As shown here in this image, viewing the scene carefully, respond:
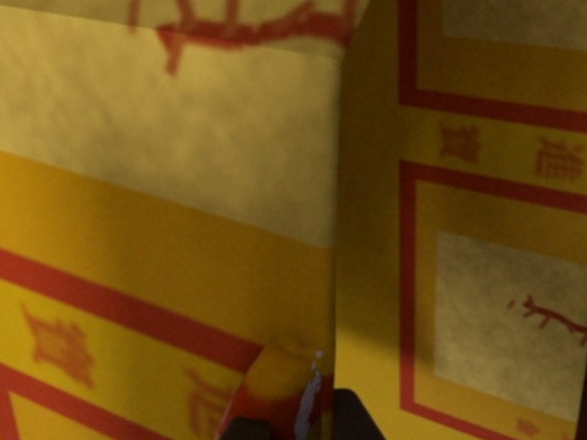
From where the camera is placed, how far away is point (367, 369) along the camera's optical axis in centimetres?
31.6

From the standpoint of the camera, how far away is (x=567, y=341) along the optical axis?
25.4 centimetres

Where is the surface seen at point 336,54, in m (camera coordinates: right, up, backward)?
(0.005, 0.017, -0.078)

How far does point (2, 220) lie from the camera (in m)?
0.12

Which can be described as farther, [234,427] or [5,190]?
[5,190]

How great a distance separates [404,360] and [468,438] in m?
0.04

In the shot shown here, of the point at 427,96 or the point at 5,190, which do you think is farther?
the point at 427,96

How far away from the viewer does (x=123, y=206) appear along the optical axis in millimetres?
102

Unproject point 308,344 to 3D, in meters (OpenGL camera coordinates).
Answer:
(0.002, -0.016, -0.096)

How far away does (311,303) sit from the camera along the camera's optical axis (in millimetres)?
92

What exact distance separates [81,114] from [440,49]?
6.18 inches

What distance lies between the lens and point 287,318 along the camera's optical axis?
9.6cm

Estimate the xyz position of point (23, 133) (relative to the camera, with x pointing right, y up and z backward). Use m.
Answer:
(-0.038, 0.012, -0.106)

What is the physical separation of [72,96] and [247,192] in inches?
1.09

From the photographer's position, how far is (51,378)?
0.430 ft

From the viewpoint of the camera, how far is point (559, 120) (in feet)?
0.72

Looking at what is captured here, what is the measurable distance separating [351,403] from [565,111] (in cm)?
15.1

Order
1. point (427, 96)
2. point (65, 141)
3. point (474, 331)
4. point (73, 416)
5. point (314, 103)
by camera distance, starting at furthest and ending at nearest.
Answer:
point (474, 331) → point (427, 96) → point (73, 416) → point (65, 141) → point (314, 103)

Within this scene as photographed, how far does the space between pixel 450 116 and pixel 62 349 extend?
155 millimetres

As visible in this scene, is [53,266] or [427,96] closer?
[53,266]

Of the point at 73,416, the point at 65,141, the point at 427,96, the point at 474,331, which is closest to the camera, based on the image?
the point at 65,141

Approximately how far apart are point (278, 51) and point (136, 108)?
23 millimetres

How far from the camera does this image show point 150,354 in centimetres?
11.4
